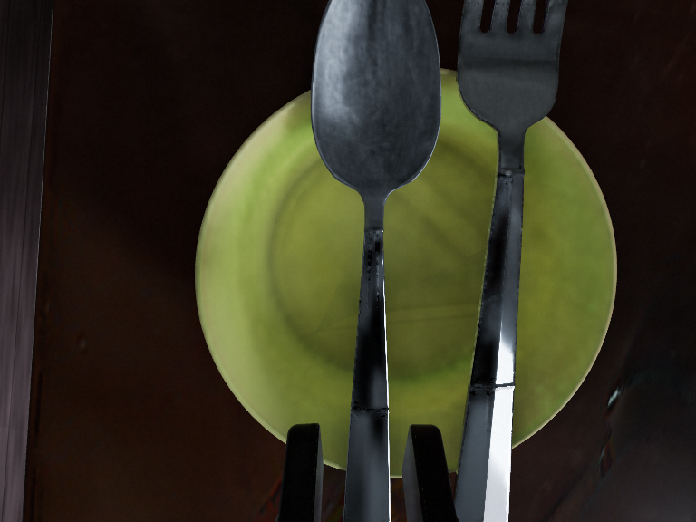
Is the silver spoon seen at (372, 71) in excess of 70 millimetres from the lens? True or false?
True
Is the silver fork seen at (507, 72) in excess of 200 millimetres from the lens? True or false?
False
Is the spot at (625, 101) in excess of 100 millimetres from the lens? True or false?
True
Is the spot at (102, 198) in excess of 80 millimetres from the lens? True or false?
True
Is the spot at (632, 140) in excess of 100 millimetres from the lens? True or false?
True
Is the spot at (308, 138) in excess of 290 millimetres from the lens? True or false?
False
